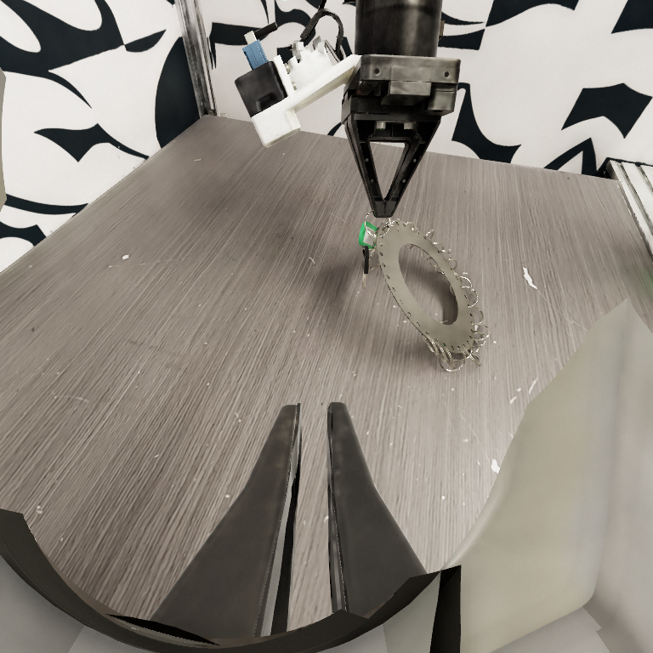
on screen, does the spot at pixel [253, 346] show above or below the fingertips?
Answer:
above
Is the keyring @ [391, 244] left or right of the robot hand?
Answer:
right
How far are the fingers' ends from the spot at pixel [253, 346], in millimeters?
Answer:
227 millimeters
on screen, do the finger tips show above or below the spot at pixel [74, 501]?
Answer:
above
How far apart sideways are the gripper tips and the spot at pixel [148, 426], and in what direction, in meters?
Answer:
left: 0.136 meters
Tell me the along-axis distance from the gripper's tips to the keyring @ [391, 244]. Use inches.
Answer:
8.6 inches
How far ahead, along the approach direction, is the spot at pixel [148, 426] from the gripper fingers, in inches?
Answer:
3.6 inches
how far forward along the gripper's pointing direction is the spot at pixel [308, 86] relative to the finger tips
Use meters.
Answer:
0.231 meters
